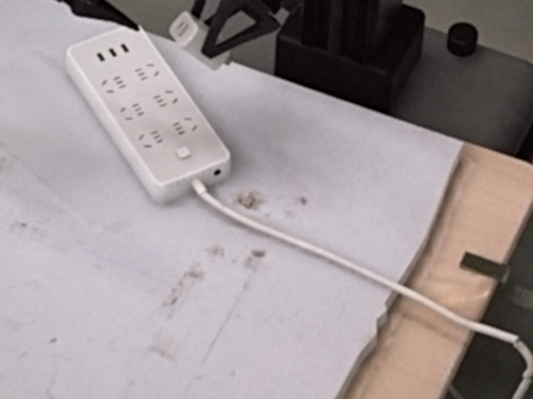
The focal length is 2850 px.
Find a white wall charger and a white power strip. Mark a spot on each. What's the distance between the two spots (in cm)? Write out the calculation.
White wall charger: pixel (185, 29), depth ≈ 283.0 cm
White power strip: pixel (148, 116), depth ≈ 292.3 cm
Gap in the image plane ≈ 9.4 cm
Depth gap = 292.3 - 283.0 = 9.3 cm
Distance = sqrt(gap in the image plane^2 + depth gap^2) = sqrt(9.4^2 + 9.3^2) = 13.2 cm
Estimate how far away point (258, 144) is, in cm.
294.5
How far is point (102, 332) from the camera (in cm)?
278.0
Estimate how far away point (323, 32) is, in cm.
355.4
